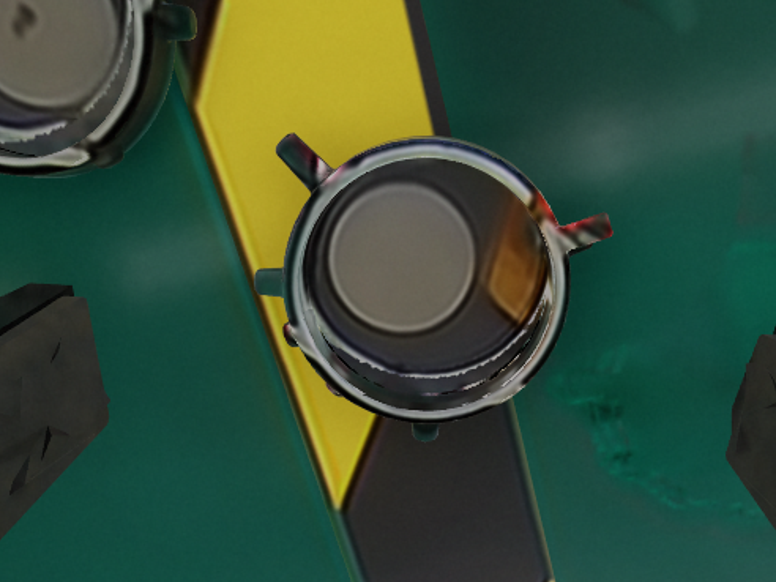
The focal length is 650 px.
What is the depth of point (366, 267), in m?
0.112
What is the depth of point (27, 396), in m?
0.057
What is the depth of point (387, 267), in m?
0.112
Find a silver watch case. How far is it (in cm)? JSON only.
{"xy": [387, 322], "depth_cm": 11.5}
